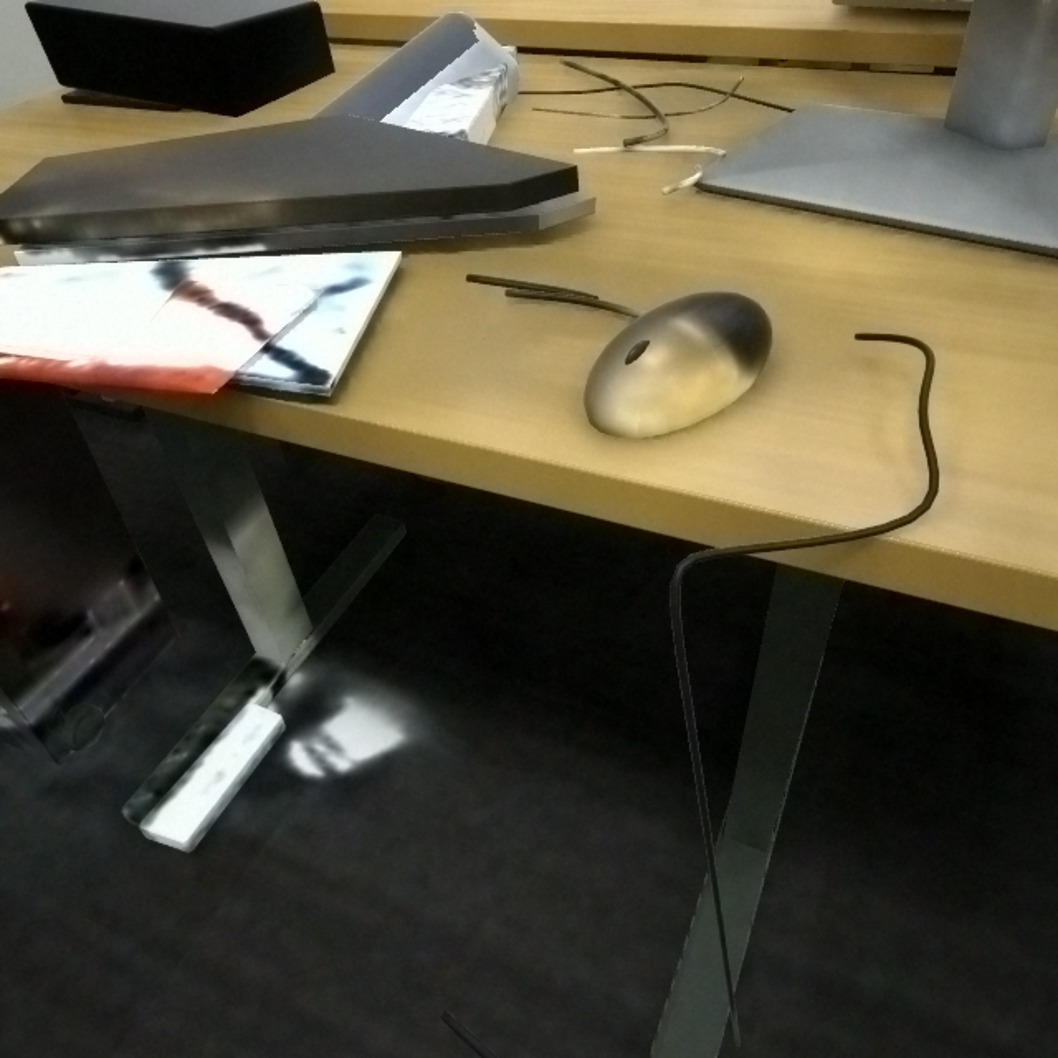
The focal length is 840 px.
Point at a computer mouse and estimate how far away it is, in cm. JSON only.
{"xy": [693, 357], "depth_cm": 33.8}
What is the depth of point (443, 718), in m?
1.125
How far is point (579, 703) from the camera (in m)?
1.128
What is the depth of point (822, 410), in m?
0.352
